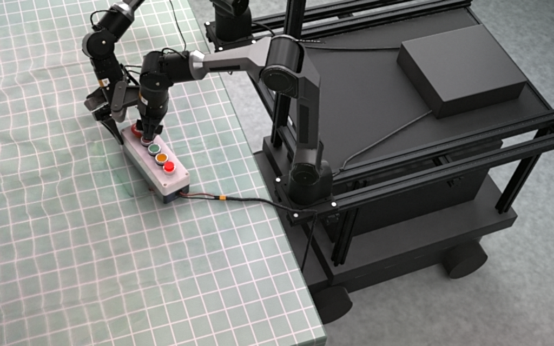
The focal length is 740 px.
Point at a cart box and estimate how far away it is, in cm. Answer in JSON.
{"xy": [443, 67], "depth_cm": 194.5}
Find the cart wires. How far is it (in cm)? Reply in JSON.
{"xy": [381, 140], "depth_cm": 185.4}
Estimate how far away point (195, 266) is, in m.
1.525
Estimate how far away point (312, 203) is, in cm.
167.0
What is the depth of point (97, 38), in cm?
156.2
